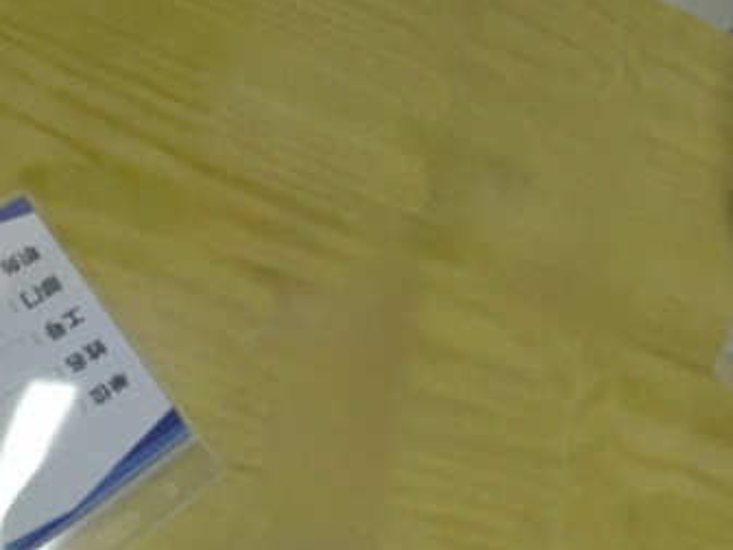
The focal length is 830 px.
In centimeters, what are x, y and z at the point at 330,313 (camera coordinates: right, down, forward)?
(-1.4, 1.4, 31.0)

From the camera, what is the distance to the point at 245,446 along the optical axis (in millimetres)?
285

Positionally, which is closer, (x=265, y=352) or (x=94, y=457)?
(x=94, y=457)

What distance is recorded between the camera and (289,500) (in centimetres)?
28.5

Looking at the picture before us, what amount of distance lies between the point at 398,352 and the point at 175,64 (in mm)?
140

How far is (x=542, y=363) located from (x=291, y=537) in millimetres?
123

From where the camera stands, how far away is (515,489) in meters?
0.319

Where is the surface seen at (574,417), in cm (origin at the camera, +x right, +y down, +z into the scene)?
(8.1, 5.6, 33.7)

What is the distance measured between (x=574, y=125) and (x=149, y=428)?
0.760ft

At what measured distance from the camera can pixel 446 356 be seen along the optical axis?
1.061 feet

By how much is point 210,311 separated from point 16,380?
0.068 metres

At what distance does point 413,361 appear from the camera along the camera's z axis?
0.318 m

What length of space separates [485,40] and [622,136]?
0.079 m

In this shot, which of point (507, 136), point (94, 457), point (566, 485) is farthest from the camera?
point (507, 136)

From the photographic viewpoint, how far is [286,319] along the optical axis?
0.994 ft

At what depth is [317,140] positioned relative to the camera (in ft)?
1.078

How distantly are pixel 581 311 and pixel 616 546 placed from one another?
0.300ft

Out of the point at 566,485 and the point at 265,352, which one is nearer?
the point at 265,352

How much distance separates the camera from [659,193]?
0.389 m

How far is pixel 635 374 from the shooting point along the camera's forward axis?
1.164 feet

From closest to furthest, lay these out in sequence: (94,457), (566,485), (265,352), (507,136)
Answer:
(94,457) < (265,352) < (566,485) < (507,136)

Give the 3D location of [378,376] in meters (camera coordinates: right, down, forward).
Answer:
(0.004, 0.037, 0.310)
